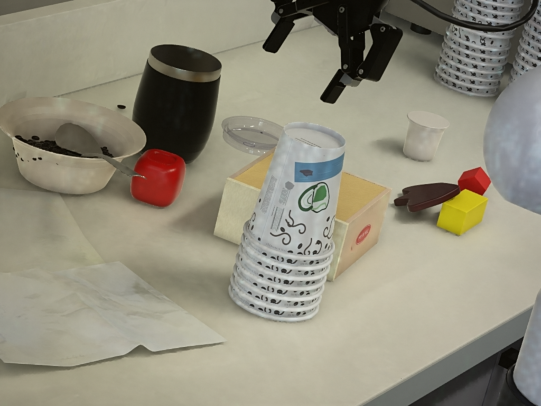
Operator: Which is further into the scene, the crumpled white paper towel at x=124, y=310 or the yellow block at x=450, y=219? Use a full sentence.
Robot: Comparing the yellow block at x=450, y=219 and the crumpled white paper towel at x=124, y=310, the more distant object is the yellow block.
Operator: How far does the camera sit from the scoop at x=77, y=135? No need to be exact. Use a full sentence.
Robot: From where the picture was taken, the scoop at x=77, y=135 is about 7 ft away.
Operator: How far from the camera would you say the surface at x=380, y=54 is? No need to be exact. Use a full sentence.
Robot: The depth of the surface at x=380, y=54 is 7 ft.
